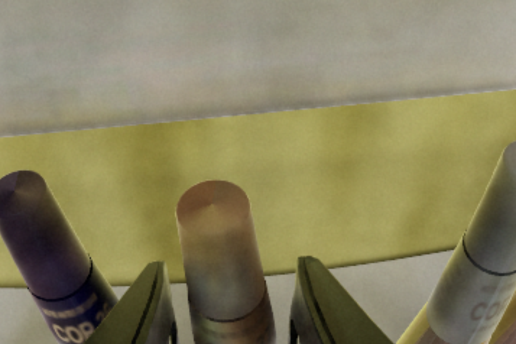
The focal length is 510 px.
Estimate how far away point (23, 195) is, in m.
0.074
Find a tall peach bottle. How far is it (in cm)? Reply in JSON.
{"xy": [214, 226], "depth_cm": 6.7}
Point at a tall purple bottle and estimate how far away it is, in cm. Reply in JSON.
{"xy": [83, 305], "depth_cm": 8.7}
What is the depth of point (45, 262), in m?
0.078
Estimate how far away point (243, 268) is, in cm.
7.2
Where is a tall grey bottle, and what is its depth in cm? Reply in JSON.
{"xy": [484, 247], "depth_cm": 7.8}
